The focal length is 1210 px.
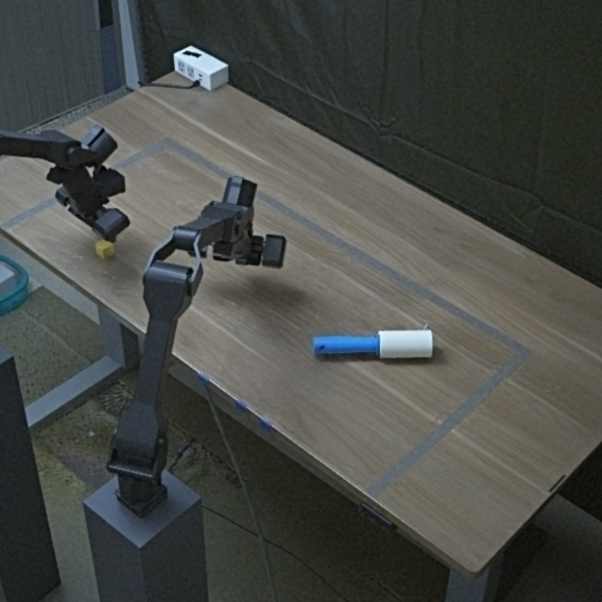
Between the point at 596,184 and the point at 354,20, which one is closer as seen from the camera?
the point at 596,184

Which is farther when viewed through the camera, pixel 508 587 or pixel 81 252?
pixel 508 587

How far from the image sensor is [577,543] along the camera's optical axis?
2860 millimetres

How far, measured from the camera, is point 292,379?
87.61 inches

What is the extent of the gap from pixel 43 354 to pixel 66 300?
0.224 m

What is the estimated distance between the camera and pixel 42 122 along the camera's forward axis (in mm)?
4146

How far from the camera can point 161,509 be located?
2.003 metres

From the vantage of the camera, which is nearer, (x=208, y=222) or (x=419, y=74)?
(x=208, y=222)

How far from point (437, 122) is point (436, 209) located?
189 mm

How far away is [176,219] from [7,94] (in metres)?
1.667

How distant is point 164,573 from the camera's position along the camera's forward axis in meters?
2.047

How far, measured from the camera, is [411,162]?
2.678 metres

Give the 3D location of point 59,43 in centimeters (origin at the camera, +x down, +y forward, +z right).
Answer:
(-86.3, 403.3, -80.7)

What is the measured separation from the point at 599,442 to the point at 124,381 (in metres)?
1.500

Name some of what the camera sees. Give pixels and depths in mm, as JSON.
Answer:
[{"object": "white power supply box", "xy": [197, 68], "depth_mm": 2937}, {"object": "lint roller", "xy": [341, 345], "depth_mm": 2244}, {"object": "white cylinder", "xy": [418, 343], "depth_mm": 2237}]

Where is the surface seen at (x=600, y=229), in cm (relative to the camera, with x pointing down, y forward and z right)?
(-14.3, 240.5, 59.9)

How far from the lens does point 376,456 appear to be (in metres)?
2.090

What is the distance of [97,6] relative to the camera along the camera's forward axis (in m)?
4.054
